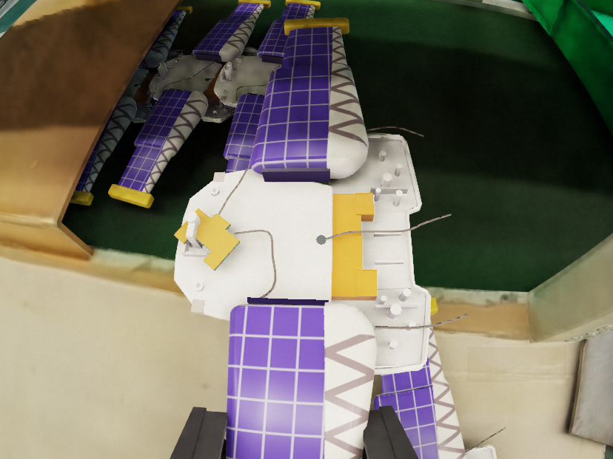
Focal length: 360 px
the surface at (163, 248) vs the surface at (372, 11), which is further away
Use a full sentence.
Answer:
Ranking the surface at (163, 248) and the surface at (372, 11) by depth, the farther comes out as the surface at (372, 11).
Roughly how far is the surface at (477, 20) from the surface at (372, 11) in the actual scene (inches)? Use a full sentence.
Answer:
Between the surface at (477, 20) and the surface at (372, 11), the distance is 5.8 inches.
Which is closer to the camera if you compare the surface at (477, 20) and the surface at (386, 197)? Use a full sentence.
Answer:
Of the surface at (477, 20) and the surface at (386, 197), the camera is closer to the surface at (386, 197).
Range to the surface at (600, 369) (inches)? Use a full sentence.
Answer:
The surface at (600, 369) appears at a camera distance of 7.5 inches.
